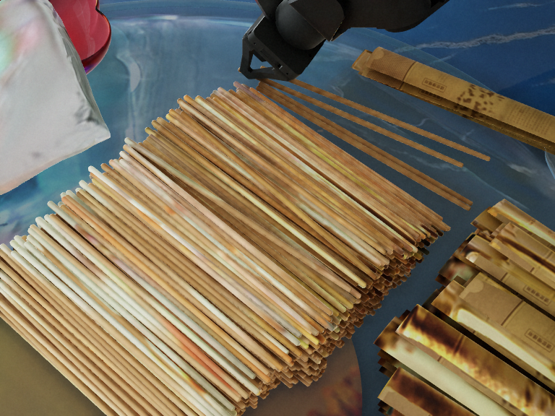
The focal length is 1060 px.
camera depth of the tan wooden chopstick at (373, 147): 1100 millimeters.
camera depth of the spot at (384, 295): 978 millimeters.
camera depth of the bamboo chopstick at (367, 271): 933 millimeters.
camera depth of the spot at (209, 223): 969 millimeters.
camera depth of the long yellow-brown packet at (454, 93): 1122 millimeters.
